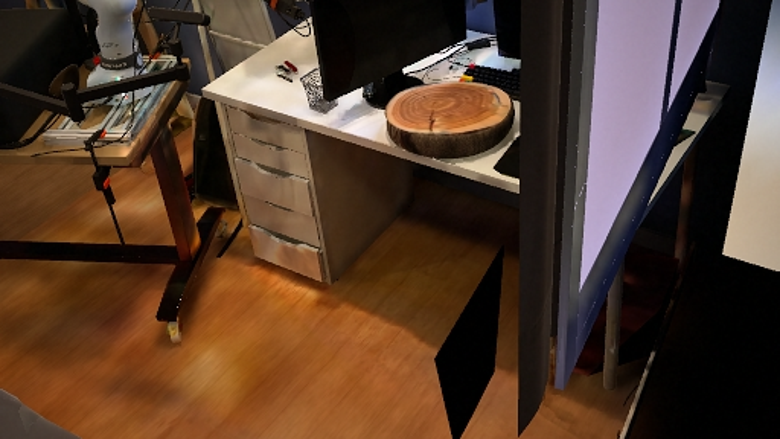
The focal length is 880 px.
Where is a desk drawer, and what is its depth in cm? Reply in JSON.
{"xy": [276, 128], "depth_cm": 289.6}
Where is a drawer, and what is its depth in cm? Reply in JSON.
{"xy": [288, 224], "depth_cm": 315.1}
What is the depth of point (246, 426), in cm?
276.0
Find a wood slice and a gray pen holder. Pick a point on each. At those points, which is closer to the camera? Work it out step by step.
Wood slice: pixel (476, 116), depth ≈ 254.5 cm
Gray pen holder: pixel (320, 107), depth ≈ 280.9 cm
Depths: 254.5 < 280.9
Answer: wood slice
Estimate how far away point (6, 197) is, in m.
3.88
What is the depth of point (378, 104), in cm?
276.8
